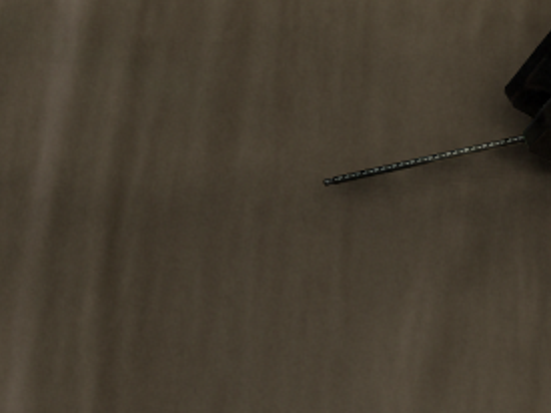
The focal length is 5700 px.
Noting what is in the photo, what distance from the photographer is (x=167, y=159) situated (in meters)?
1.523

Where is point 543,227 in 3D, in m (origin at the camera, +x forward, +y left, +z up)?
(1.501, -0.071, -0.006)

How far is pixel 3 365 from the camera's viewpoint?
1.457 m

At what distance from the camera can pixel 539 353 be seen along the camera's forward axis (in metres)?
1.461

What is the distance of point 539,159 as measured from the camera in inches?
59.97

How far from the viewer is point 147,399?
1447 millimetres

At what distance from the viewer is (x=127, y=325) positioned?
1469mm

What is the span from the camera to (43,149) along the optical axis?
152.6 centimetres

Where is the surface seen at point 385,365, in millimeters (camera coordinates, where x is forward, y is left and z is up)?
(1457, -28, -41)

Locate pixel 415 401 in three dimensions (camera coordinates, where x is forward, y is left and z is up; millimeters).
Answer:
(1446, -36, -50)

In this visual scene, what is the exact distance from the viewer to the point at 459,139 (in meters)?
1.530

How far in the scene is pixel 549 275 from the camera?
4.874 ft
